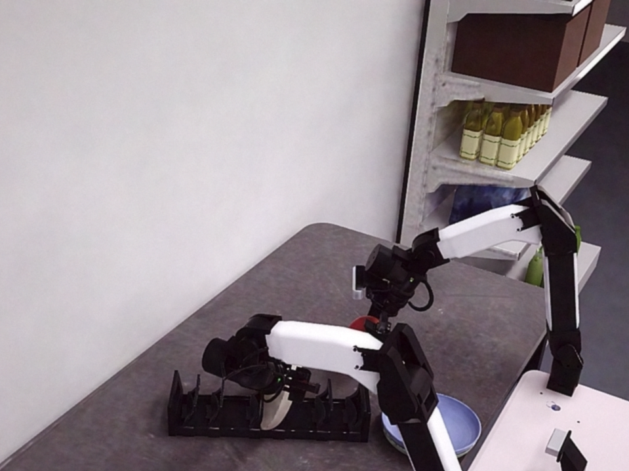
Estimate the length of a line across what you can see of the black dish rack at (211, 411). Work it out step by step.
True size ≈ 40.8 cm
Opposite edges: (168, 402), (371, 411)
Size in pixels = √((371 - 168)² + (411 - 402)²) = 203 px
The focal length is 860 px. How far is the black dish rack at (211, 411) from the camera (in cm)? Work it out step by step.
Depth = focal length × true size / size in pixels = 860 × 40.8 / 203 = 172.8 cm
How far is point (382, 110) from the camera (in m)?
2.70
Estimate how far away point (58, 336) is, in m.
1.70
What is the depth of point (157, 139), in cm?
176.1
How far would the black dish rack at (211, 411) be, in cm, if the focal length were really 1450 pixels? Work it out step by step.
Depth = focal length × true size / size in pixels = 1450 × 40.8 / 203 = 291.4 cm
